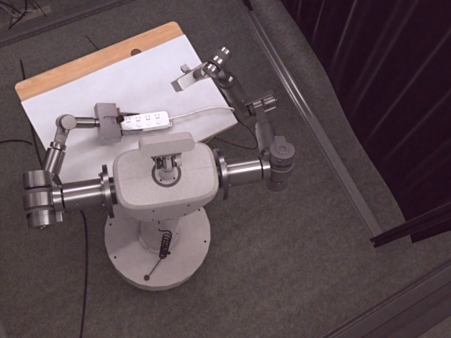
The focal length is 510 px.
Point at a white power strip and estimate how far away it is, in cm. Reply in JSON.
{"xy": [156, 121], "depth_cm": 222.5}
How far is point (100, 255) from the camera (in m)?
2.69
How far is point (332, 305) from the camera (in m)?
2.79
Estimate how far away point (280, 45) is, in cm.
325.9
